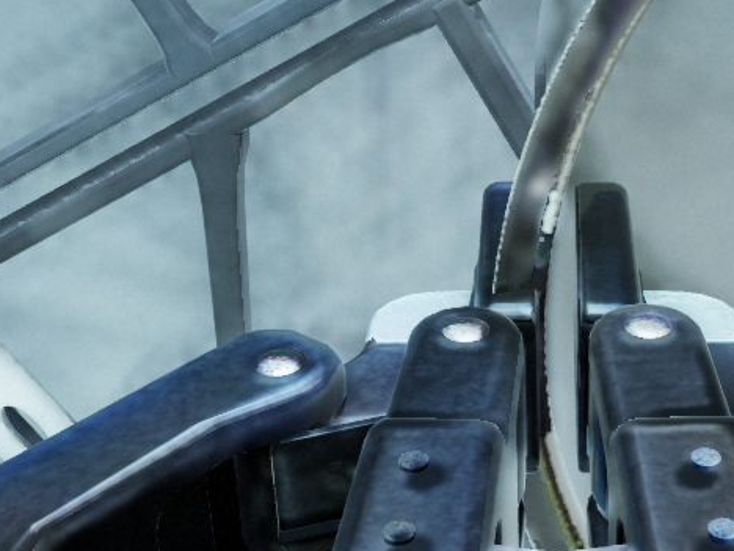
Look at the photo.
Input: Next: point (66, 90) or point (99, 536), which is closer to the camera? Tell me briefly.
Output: Point (99, 536), I think.
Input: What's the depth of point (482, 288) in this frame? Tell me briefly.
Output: Somewhere near 15.1 cm.
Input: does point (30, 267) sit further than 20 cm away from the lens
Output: Yes.
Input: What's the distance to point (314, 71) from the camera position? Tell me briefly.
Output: Around 28.0 cm.
